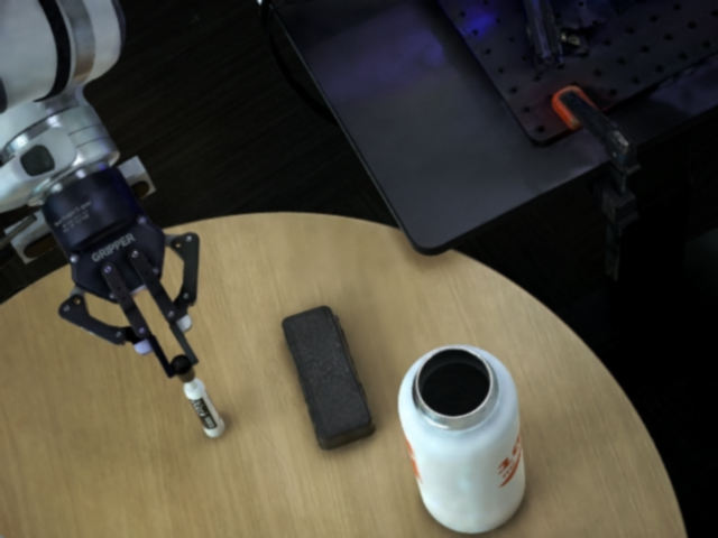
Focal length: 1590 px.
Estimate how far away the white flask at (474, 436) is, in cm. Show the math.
True size ≈ 8.8 cm
Edge pixels: (409, 452), (520, 425)
Size in pixels = √((520 - 409)² + (452 - 425)²) = 114 px
Distance from the camera = focal length · true size / size in pixels = 1590 · 8.8 / 114 = 122.7 cm
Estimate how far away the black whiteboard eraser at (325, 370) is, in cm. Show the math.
True size ≈ 12.8 cm
Edge pixels: (305, 310), (349, 442)
Size in pixels = √((349 - 305)² + (442 - 310)²) = 139 px
Distance from the camera = focal length · true size / size in pixels = 1590 · 12.8 / 139 = 146.4 cm
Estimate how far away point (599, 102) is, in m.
1.471
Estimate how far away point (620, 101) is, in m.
1.469
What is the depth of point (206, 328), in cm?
146.7
